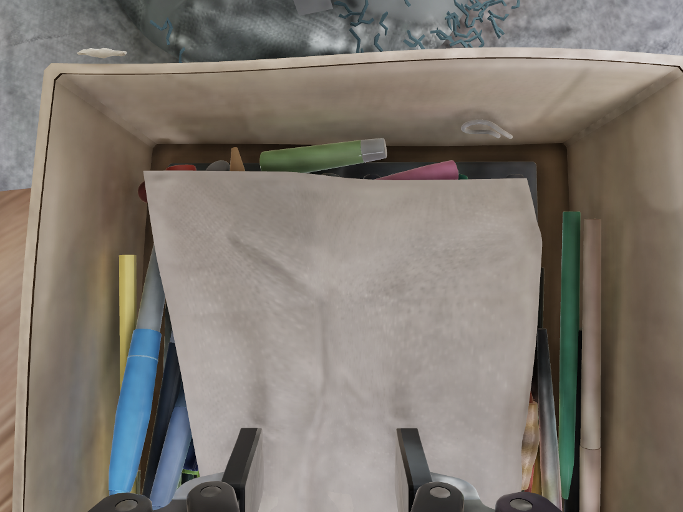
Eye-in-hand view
Which of the spot at pixel column 653, row 57 and the spot at pixel column 181, row 206 is at the greater distance from the camera?
the spot at pixel column 181, row 206

Which of the spot at pixel column 608, row 230 and the spot at pixel column 662, row 302 is at the greater distance from the camera?
the spot at pixel column 608, row 230

I'd like the distance from the camera to the spot at pixel column 75, row 487. In mm, please.
216mm

